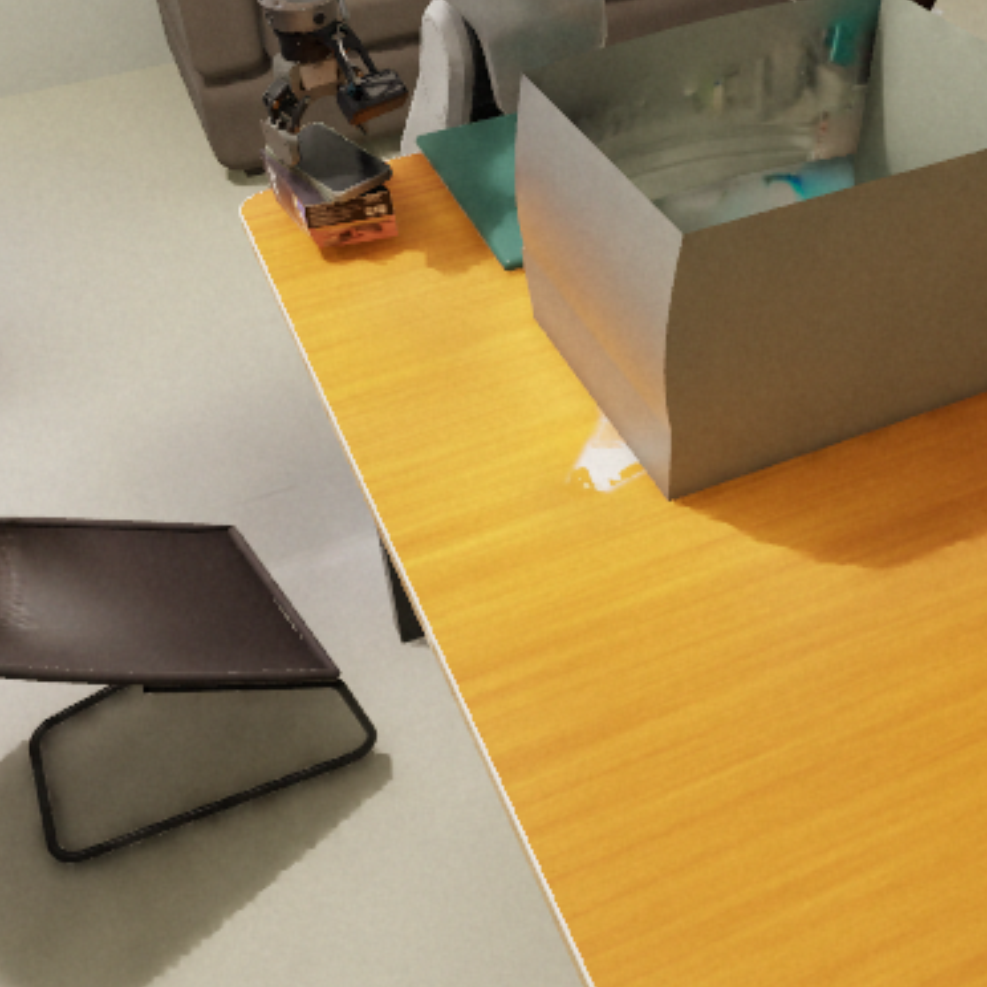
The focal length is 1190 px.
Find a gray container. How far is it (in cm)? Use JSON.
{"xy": [675, 200], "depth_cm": 129.0}
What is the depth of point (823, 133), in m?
1.268
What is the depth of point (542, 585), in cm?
96.0
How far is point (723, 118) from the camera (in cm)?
121.8
